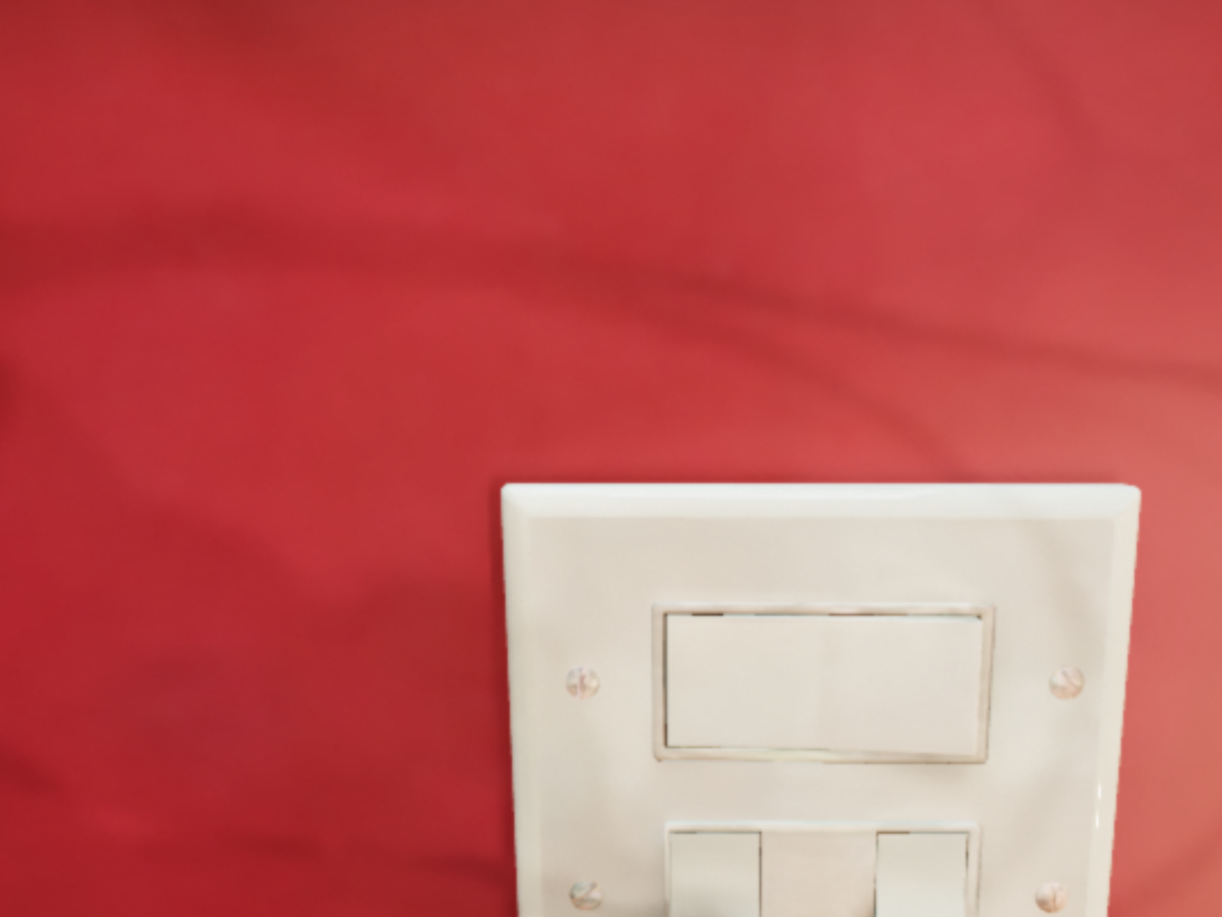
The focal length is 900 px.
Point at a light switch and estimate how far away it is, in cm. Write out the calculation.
Location: (769, 682)
Endpoints: (667, 682), (979, 685)
Apparent size = √((979 − 667)² + (685 − 682)²) = 312 px
Physical size ≈ 6.0 cm
Distance from the camera = focal length × physical size ÷ apparent size = 900 × 6.0 ÷ 312 = 17.3 cm
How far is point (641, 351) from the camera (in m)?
0.173
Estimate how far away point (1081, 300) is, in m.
0.173
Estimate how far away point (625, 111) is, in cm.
16.6
